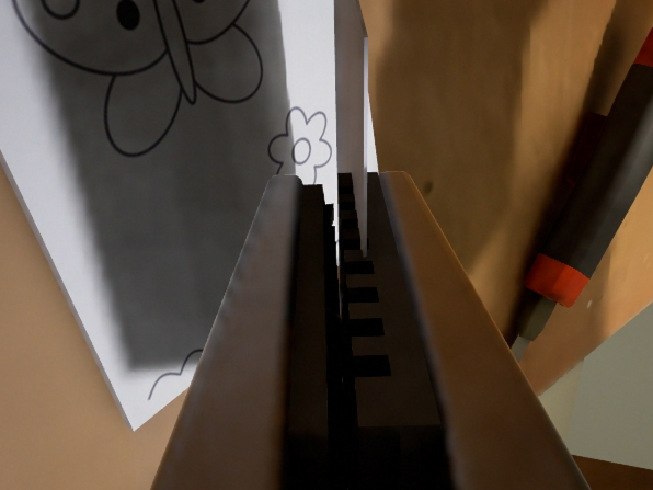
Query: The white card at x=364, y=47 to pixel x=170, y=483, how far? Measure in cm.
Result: 2.7cm
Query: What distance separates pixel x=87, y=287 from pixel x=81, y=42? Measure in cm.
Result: 4.5cm
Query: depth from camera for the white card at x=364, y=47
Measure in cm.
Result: 4.1cm
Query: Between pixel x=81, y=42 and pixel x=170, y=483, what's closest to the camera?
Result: pixel x=170, y=483
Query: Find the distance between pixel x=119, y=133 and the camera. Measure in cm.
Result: 12.4cm
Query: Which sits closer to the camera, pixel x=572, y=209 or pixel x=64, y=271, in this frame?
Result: pixel x=64, y=271
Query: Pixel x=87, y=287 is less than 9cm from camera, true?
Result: no
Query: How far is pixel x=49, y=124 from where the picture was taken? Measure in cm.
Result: 11.3cm
